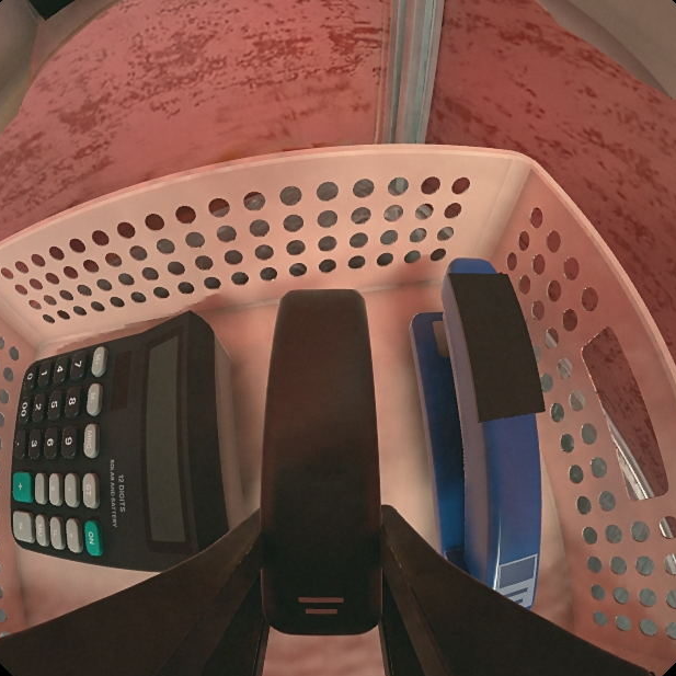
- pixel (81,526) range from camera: 3.8 inches
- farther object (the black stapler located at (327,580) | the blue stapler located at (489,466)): the blue stapler
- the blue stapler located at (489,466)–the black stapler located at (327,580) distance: 2.5 inches
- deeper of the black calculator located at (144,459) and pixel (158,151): pixel (158,151)
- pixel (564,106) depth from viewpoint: 5.1 inches
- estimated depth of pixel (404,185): 12.3 inches
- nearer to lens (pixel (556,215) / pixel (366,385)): pixel (366,385)
